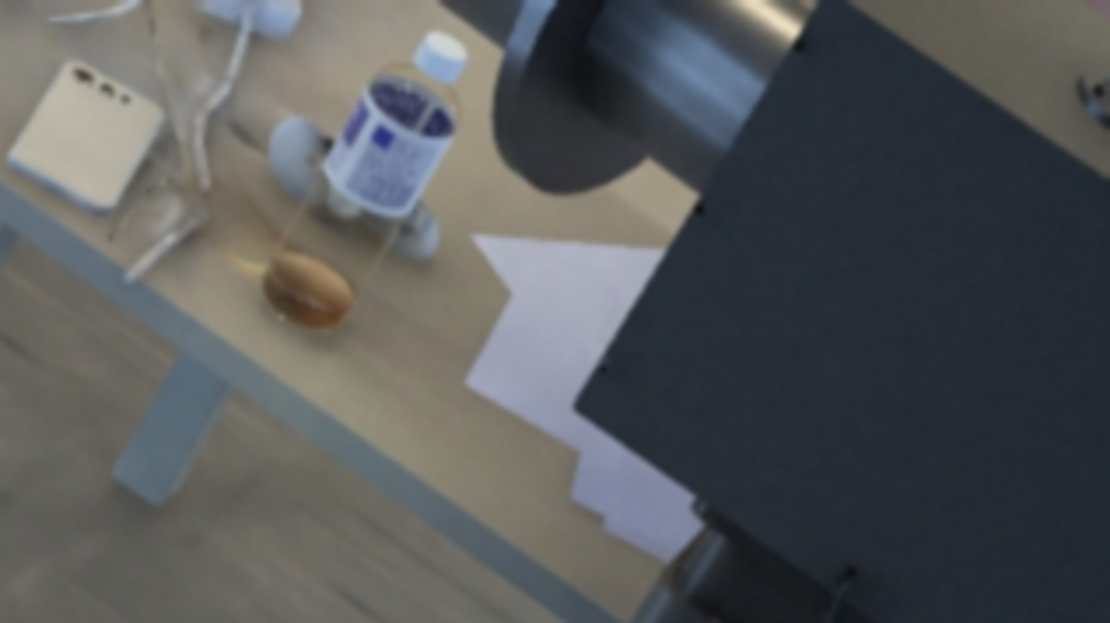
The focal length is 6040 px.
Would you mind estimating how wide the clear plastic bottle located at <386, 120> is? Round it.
6 centimetres.
